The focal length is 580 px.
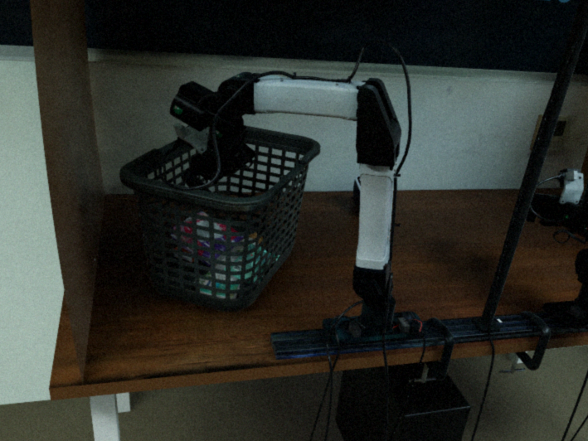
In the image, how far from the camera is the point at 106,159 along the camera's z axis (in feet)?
5.402

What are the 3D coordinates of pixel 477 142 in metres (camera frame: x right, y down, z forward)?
(0.596, -0.254, 1.890)

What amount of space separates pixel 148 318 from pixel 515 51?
1.387 m

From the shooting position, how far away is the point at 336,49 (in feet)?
5.566

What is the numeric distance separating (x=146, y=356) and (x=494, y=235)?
3.443 feet

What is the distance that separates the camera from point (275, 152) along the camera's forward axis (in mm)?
1750

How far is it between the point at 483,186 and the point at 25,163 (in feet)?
4.637

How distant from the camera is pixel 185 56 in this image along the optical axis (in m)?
1.605

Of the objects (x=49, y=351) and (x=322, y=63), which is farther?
(x=49, y=351)

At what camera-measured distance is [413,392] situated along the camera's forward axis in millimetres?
1486

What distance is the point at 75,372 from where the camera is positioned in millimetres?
1002

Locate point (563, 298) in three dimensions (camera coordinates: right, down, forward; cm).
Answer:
(64.0, 18.6, 135.1)

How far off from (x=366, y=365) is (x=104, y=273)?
0.613 m

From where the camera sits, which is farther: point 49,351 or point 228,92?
point 49,351

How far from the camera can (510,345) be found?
3.852 ft

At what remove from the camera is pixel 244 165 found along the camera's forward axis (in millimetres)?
1098

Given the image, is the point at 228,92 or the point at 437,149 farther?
the point at 437,149

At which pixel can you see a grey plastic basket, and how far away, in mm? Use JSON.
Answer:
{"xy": [182, 287], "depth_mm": 1178}
